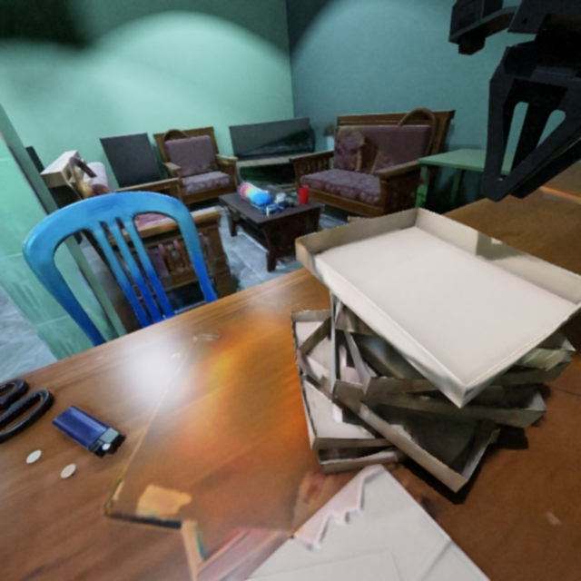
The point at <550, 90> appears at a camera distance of 161 millimetres.
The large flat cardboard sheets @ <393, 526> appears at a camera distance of 200 millimetres.
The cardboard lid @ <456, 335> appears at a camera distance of 167 millimetres.
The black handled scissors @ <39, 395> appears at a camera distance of 323 millimetres.
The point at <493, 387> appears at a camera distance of 239 millimetres.
